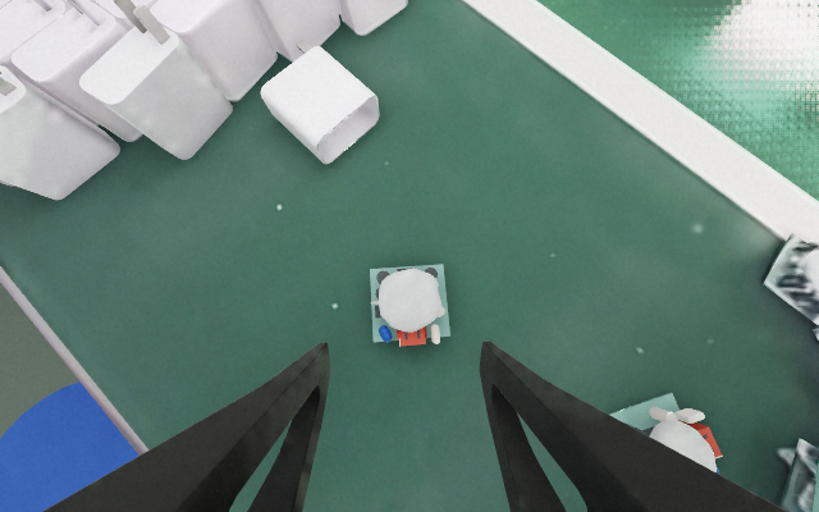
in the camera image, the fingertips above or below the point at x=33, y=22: below
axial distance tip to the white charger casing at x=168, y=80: 9.9cm
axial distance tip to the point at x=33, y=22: 10.8cm
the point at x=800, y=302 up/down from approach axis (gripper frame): down 1.9cm
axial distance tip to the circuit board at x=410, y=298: 4.8cm
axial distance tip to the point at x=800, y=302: 6.0cm
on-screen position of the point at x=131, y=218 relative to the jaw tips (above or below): above
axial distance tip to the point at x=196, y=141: 12.2cm
